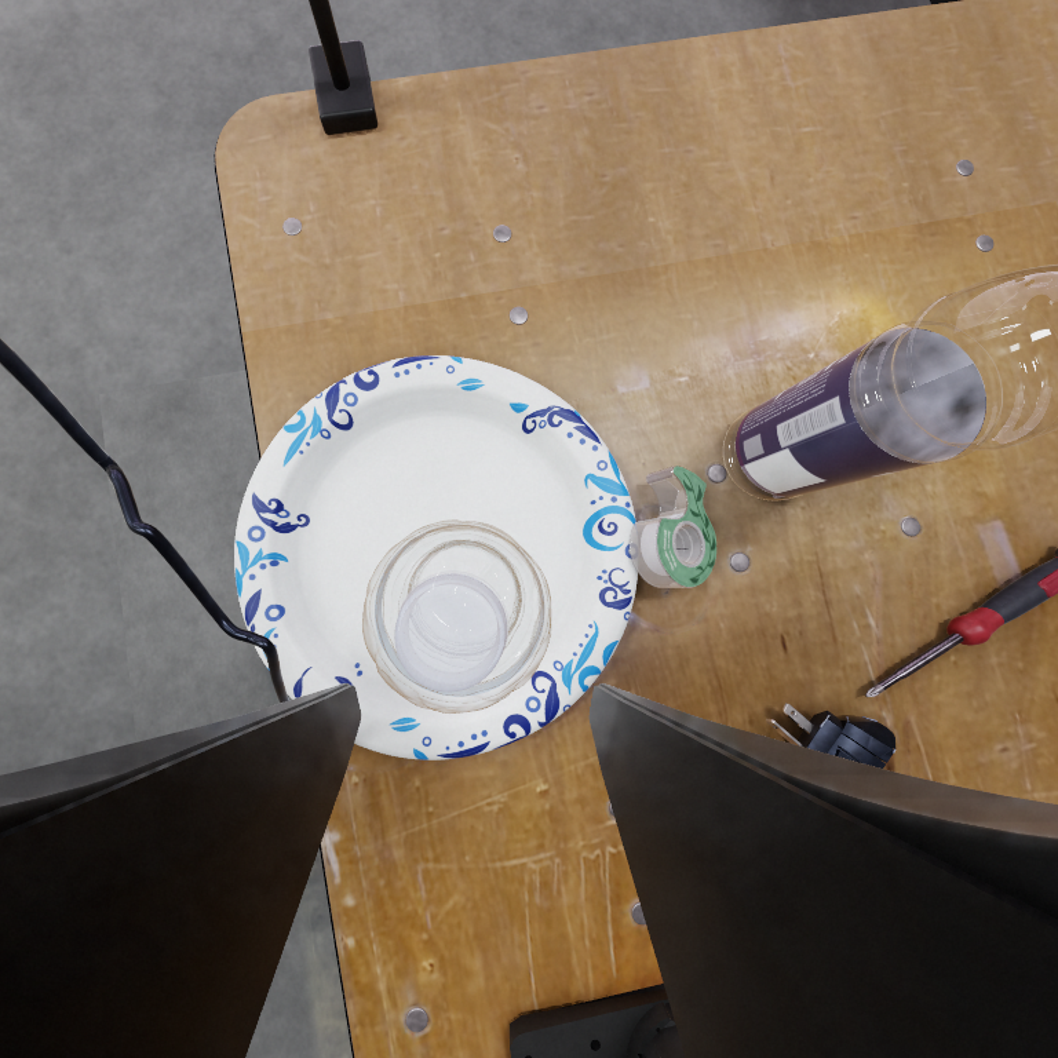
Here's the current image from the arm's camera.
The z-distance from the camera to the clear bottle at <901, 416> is 7.1 in.
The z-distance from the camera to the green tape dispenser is 9.8 in.
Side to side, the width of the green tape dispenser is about 2.0 in.
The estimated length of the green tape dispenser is 3.0 in.
